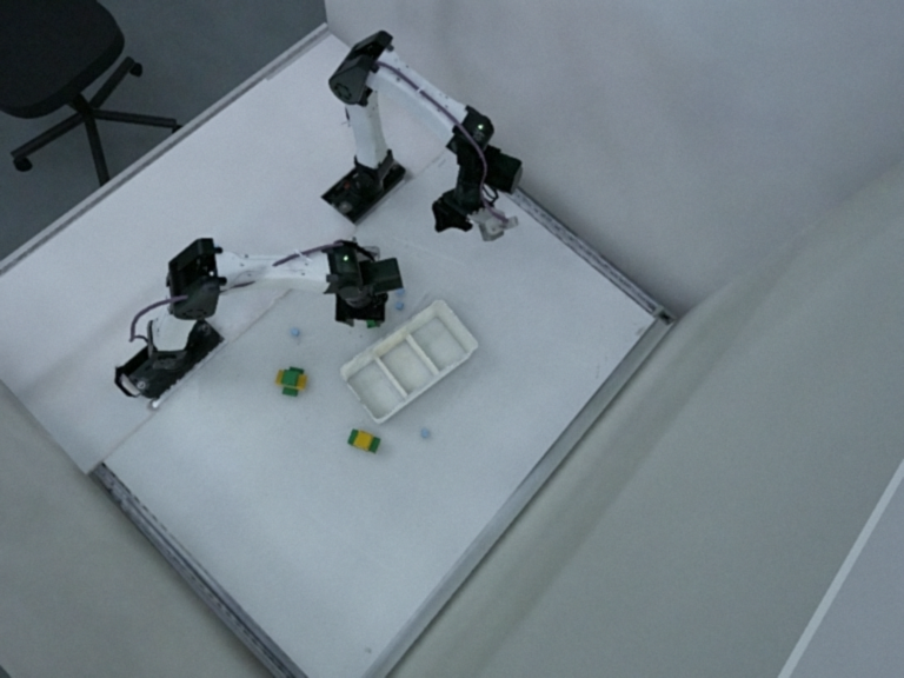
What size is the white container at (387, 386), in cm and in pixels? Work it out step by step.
Real size: about 29.1 cm
Edges: (357, 397), (460, 320)
Size in the image = sqrt((460 - 357)^2 + (397 - 320)^2) = 129 px
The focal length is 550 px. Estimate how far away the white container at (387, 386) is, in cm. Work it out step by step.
Distance = focal length * real size / size in the image = 550 * 29.1 / 129 = 124.1 cm
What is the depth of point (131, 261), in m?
1.28
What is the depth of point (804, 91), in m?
0.83
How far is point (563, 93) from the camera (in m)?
1.14
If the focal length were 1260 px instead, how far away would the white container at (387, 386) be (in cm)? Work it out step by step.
Distance = focal length * real size / size in the image = 1260 * 29.1 / 129 = 284.2 cm
